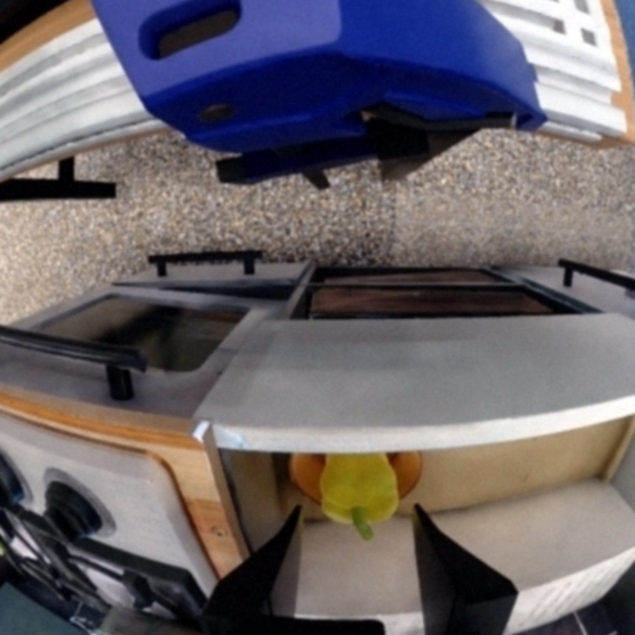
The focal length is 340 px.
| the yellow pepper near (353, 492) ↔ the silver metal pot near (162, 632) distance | 0.149 m |
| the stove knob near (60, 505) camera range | 0.115 m |
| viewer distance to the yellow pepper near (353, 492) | 0.160 m |
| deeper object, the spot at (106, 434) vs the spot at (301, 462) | the spot at (301, 462) |
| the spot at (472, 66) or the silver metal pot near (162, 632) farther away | the silver metal pot near (162, 632) |
